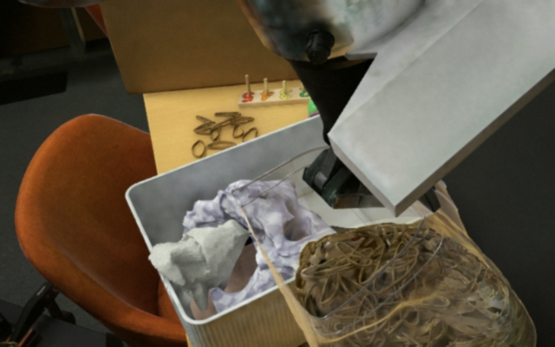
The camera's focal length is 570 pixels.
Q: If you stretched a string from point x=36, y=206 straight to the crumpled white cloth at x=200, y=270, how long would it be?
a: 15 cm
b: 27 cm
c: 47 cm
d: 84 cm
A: c
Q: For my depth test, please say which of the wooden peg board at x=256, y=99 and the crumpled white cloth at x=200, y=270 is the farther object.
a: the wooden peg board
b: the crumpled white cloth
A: a
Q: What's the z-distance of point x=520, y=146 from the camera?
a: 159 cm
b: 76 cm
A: b
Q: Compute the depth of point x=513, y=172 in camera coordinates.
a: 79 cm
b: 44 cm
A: a
